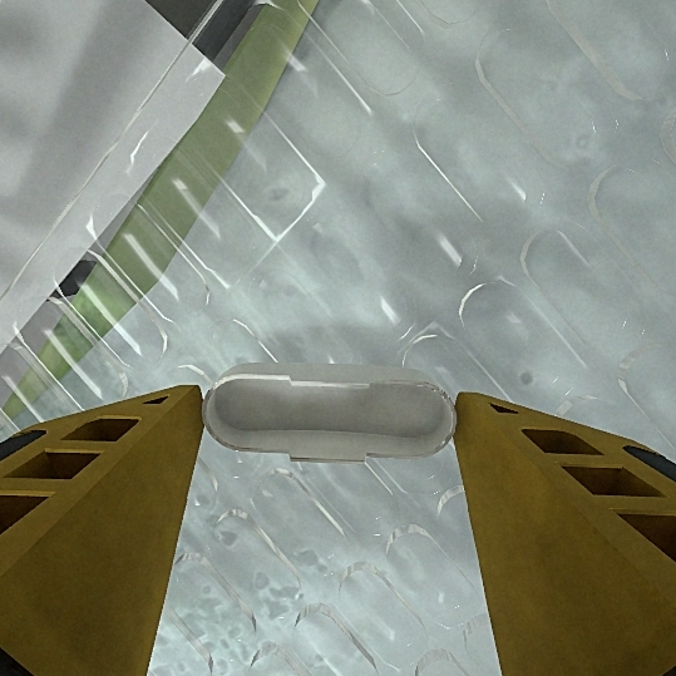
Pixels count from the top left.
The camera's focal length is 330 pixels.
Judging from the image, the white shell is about seventy millimetres long.
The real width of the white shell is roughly twenty-six millimetres.
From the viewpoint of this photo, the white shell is ninety-nine millimetres away.
